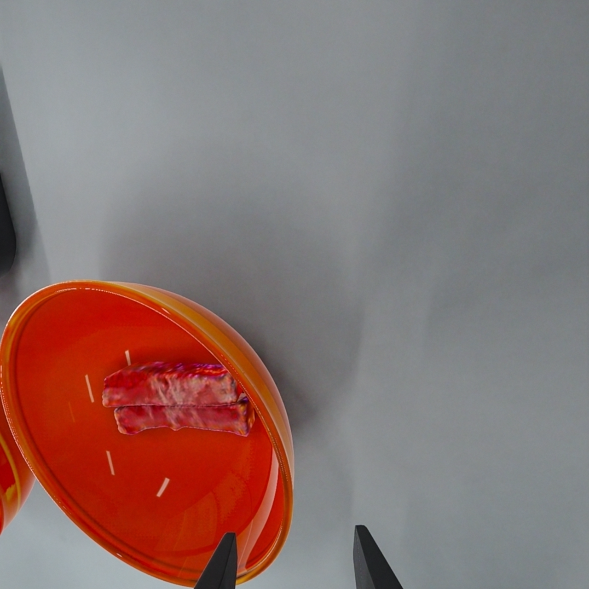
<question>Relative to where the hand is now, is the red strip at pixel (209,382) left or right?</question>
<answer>For the red strip at pixel (209,382), it's left.</answer>
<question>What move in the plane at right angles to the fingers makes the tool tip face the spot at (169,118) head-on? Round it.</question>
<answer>The move is 2in left and 5in up.</answer>
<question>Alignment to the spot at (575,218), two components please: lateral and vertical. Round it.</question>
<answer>4in right and 4in up to line up with the spot at (575,218).</answer>
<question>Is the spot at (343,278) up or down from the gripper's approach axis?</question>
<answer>For pointing at the spot at (343,278), the required vertical shift in the gripper frame is up.</answer>
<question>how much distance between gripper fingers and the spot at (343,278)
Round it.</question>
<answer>About 4in from the spot at (343,278).</answer>
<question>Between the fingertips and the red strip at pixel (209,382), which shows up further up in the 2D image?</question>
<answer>The red strip at pixel (209,382) is further up in the 2D image.</answer>
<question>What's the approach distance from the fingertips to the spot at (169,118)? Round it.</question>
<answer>Roughly 4in.</answer>
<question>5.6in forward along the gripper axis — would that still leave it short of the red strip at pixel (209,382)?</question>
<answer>no</answer>
